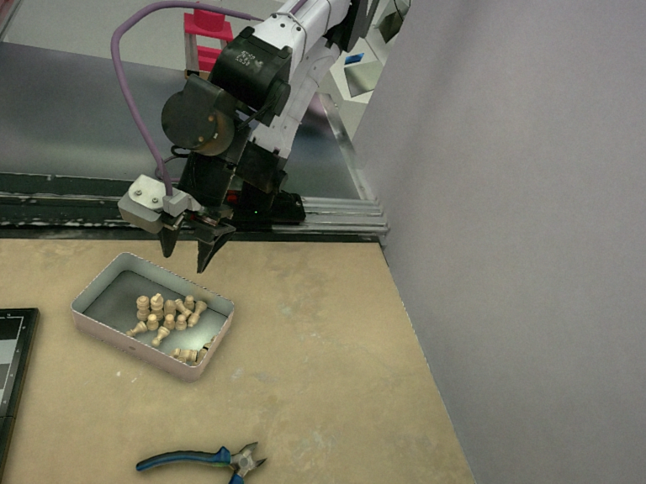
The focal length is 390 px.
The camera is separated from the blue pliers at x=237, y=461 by 48.7cm.
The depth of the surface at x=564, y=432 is 48.8cm.
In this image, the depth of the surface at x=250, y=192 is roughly 71.0cm.
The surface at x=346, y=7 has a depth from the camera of 55.5cm.
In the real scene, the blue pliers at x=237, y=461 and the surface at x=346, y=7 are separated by 62.2cm, point to point.
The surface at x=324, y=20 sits 52.6cm from the camera.
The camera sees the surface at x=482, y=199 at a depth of 61.7cm.
